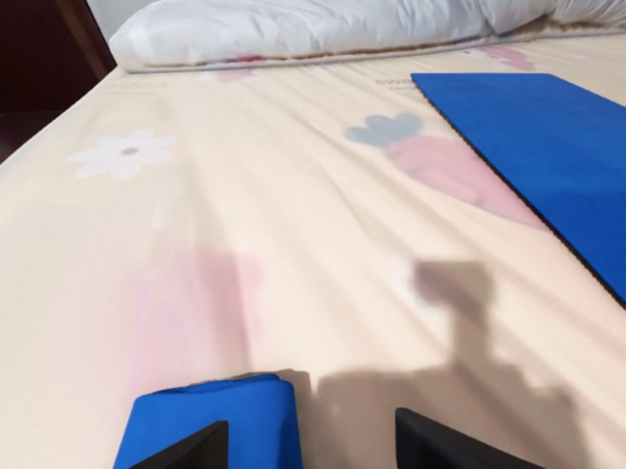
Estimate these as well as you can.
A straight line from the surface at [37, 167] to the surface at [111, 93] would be 20.9 centimeters long.
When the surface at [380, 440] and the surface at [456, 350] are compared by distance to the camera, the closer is the surface at [380, 440].
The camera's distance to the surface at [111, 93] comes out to 38.4 centimeters.
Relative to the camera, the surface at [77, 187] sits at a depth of 22.7 centimeters.
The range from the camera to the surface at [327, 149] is 29.0 centimeters.
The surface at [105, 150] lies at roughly 26.9 centimeters from the camera.
